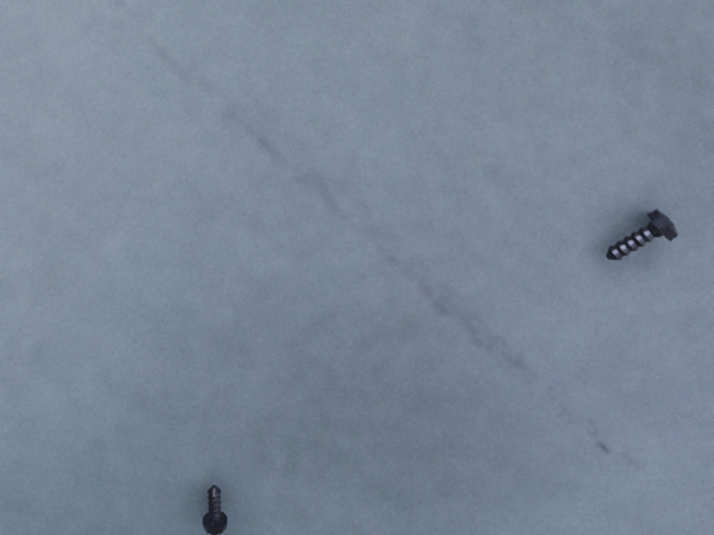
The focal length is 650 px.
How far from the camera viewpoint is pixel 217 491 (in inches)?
4.52

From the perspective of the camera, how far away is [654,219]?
9.1 centimetres

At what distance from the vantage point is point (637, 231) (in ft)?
0.309

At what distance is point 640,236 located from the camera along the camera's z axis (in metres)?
0.094

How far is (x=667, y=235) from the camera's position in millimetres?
91

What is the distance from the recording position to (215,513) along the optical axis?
116 mm

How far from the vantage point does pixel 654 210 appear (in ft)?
0.305
